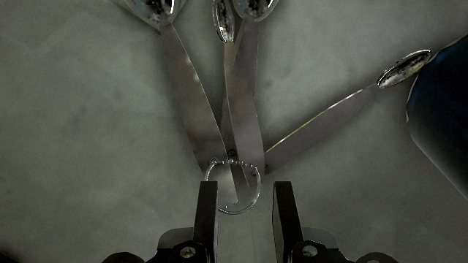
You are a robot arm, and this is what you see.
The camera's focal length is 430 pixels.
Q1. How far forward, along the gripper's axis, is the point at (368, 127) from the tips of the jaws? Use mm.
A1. 57 mm.

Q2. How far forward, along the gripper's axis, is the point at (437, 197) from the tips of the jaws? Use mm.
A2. 61 mm.

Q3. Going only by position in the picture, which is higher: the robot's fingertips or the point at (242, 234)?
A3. The robot's fingertips.

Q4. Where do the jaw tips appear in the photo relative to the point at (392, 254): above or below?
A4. Above.

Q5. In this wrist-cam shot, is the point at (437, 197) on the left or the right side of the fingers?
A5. Right.

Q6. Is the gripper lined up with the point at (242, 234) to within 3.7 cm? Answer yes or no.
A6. No.

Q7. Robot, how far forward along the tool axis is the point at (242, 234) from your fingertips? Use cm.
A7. 5.3 cm.

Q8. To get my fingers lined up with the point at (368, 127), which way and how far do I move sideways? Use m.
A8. Right 0.066 m.

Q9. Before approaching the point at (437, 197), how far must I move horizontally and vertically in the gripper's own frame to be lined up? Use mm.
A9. Right 115 mm, down 43 mm.

